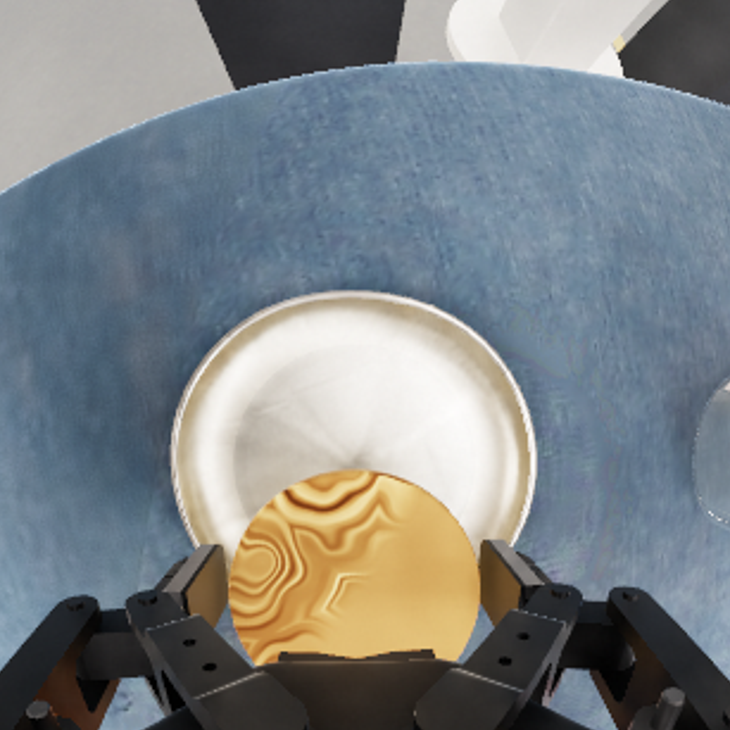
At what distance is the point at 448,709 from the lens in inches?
1.80

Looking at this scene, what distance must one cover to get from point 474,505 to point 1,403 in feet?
0.724

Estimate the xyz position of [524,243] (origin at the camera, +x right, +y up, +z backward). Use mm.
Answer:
(64, 51, -170)

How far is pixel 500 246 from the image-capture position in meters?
0.170

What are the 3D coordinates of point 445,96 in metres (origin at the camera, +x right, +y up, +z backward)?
(0.035, 0.119, -0.170)

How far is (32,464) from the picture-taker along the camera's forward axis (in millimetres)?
161

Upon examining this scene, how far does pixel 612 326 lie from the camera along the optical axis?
17.2 centimetres

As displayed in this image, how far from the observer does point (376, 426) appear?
16.6 centimetres

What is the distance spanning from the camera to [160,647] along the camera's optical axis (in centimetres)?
6.1

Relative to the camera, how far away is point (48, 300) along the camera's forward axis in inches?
6.40

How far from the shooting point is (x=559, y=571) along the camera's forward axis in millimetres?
170

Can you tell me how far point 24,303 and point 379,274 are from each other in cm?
15.9

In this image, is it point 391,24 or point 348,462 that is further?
point 391,24

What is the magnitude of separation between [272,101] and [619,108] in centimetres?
16.2

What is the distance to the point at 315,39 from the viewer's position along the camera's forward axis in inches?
11.43

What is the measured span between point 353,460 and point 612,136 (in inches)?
7.59

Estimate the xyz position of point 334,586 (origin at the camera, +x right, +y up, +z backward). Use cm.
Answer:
(-0.9, -6.6, -12.1)

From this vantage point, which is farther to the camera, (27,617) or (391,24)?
(391,24)

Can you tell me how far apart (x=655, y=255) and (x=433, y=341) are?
0.384ft

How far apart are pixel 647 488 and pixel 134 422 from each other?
0.229m
